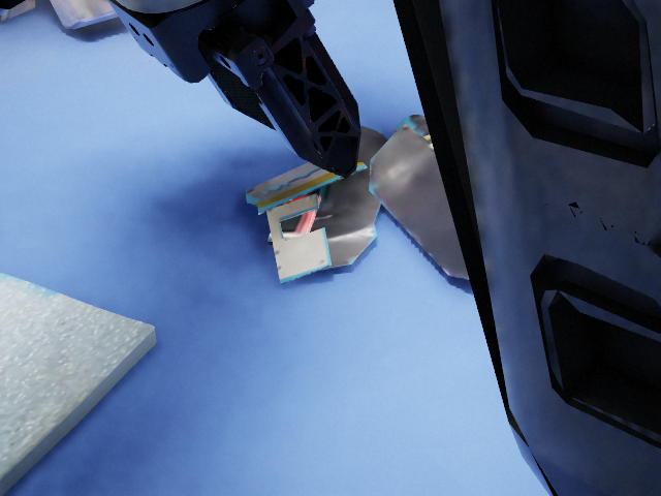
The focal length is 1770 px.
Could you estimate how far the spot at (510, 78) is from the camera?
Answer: Around 10.9 inches.
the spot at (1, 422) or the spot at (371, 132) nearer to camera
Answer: The spot at (1, 422).
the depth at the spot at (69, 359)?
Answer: Around 22.7 inches.
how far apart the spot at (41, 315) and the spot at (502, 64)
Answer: Around 13.7 inches.
